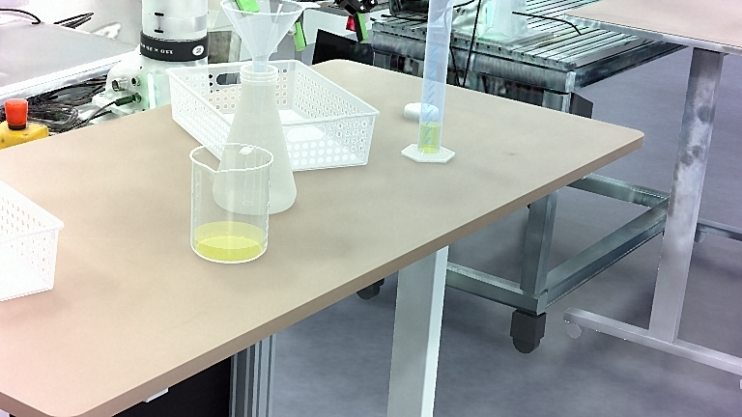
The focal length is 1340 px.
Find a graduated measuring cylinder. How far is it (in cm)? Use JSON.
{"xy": [440, 23], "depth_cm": 180.5}
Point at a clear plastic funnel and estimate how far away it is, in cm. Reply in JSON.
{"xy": [251, 24], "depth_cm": 154.3}
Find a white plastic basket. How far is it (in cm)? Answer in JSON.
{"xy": [25, 273], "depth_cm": 140.7}
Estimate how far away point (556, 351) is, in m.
3.388
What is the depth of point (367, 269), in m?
1.486
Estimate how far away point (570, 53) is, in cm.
314.6
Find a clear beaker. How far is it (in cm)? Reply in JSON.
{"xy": [219, 233], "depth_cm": 145.7}
